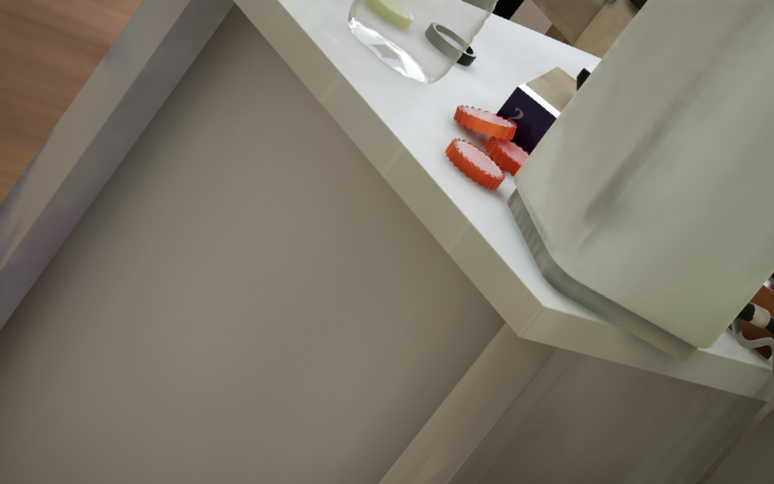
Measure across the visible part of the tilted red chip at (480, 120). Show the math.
Actual size ≈ 3.2 cm
Opposite edges: (455, 112), (514, 133)
Size in the image = √((514 - 455)² + (133 - 112)²) = 63 px
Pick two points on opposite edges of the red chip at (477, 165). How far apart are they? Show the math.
Actual size ≈ 3.2 cm
Opposite edges: (449, 144), (500, 183)
Size in the image = √((500 - 449)² + (183 - 144)²) = 64 px
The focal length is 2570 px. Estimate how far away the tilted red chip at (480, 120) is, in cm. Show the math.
Distance = focal length · actual size / size in the image = 2570 · 3.2 / 63 = 130.5 cm
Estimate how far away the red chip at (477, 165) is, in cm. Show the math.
Distance = focal length · actual size / size in the image = 2570 · 3.2 / 64 = 128.5 cm
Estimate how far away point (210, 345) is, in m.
1.355
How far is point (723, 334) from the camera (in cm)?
131.8
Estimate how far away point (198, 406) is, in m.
1.352
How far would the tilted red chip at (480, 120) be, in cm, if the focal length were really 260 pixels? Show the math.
Distance = focal length · actual size / size in the image = 260 · 3.2 / 63 = 13.2 cm
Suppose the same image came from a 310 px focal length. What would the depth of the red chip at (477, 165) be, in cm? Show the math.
Distance = focal length · actual size / size in the image = 310 · 3.2 / 64 = 15.5 cm
